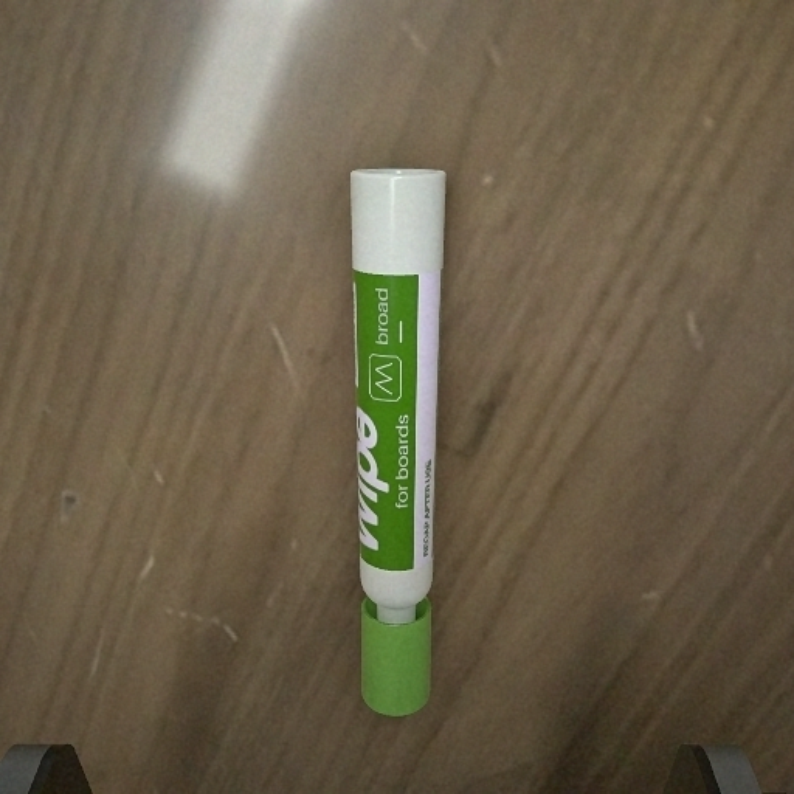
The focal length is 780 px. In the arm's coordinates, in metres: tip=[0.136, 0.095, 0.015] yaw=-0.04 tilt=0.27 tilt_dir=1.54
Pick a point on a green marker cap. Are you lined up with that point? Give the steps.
Green marker cap: pixel (393, 667)
Where the gripper would land: (384, 546)
Gap right in the image ≈ 0.002 m
Gap up in the image ≈ -0.031 m
Image right, in the arm's axes = (cos(yaw), sin(yaw)) = (cos(-0.04), sin(-0.04)) = (0.999, -0.040)
Image up, in the arm's axes = (-sin(yaw), cos(yaw)) = (0.040, 0.999)
Move = gap right · image right + gap up · image up = 0.002 · (0.999, -0.040) + (-0.031) · (0.040, 0.999) = (0.001, -0.031) m
Goal = tip + move = (0.136, 0.095) + (0.001, -0.031) = (0.137, 0.064) m
Distance to move = √(0.001² + (-0.031)²) = 0.031 m
Lined up (within 0.02 m)? 0.031 ≥ 0.02, so no
